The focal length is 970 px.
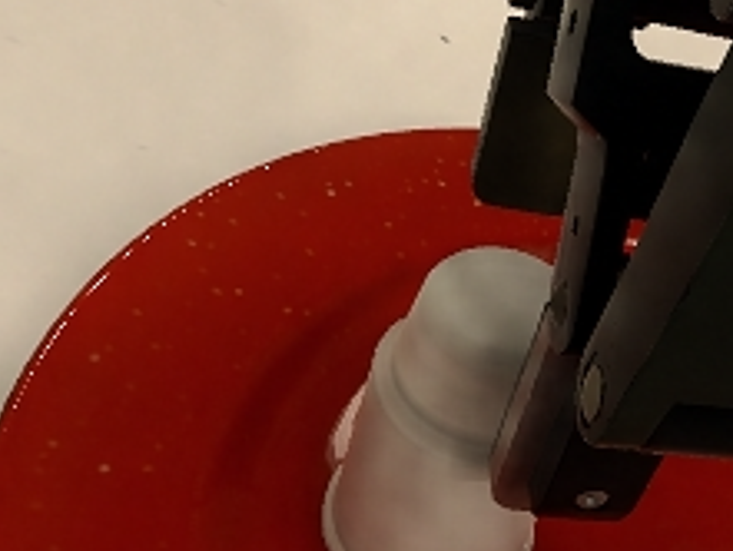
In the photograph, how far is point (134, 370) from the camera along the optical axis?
0.670 ft

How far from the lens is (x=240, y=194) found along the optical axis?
241mm

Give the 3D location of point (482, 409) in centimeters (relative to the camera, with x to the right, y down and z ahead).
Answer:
(1.9, 2.2, 15.5)

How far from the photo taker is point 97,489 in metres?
0.185

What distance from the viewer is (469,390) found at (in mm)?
153

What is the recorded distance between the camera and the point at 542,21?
0.169 metres

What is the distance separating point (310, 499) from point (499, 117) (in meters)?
0.090

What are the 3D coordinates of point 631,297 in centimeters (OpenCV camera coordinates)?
(2.3, 0.2, 8.2)

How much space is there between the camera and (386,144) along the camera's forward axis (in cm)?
26.5

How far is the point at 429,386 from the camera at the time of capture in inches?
6.22

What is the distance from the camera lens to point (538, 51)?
6.54 inches

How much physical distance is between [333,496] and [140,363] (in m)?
0.046

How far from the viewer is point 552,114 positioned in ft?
0.568

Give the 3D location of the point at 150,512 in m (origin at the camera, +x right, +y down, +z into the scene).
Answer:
(-0.038, 0.044, 0.186)
